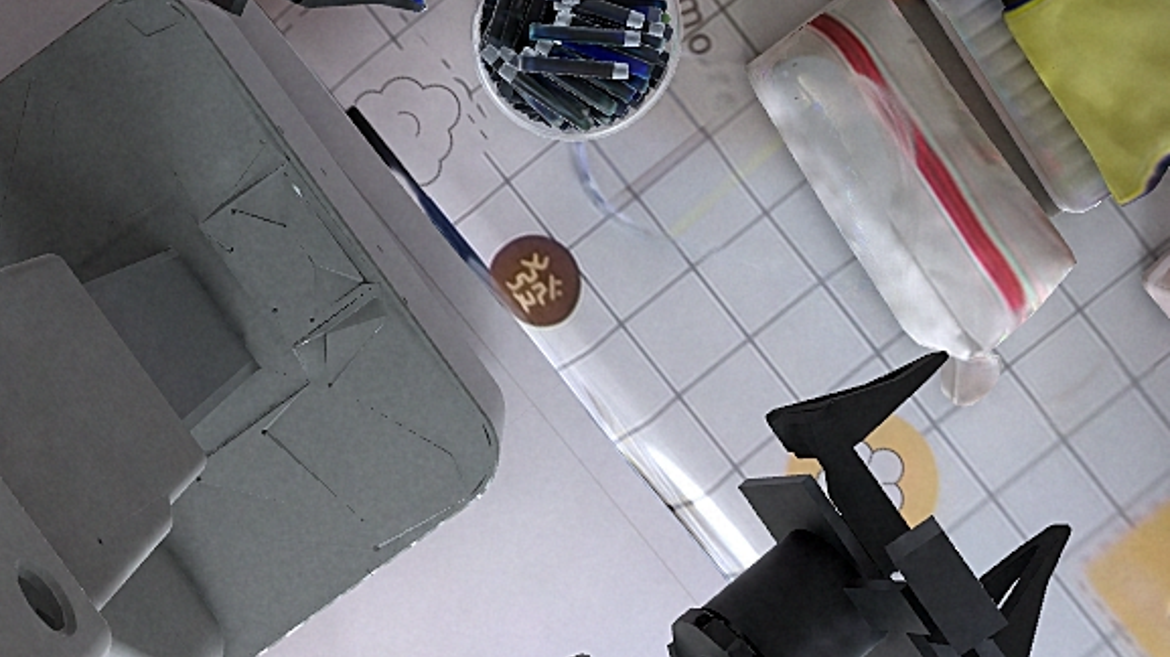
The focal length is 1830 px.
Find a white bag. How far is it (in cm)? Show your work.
Location: (964, 286)
Edges: (801, 26), (1013, 330)
Size in pixels = sqrt((1013 - 801)^2 + (330 - 26)^2) = 371 px
Physical size: about 18.1 cm
Depth = focal length * physical size / size in pixels = 1830 * 18.1 / 371 = 89.3 cm
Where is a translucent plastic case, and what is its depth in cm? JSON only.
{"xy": [974, 35], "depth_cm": 92.5}
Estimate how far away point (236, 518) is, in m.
1.484
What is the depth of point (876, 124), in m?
0.889
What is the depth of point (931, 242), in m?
0.895
